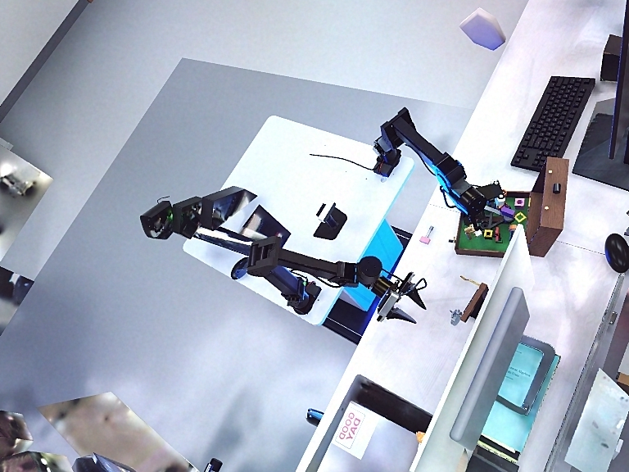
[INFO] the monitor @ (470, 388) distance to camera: 4 ft.
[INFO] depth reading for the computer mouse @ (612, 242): 5 ft.
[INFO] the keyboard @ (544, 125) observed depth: 6 ft.
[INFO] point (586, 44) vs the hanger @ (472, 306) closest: The hanger @ (472, 306).
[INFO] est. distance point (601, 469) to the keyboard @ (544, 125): 3 ft.
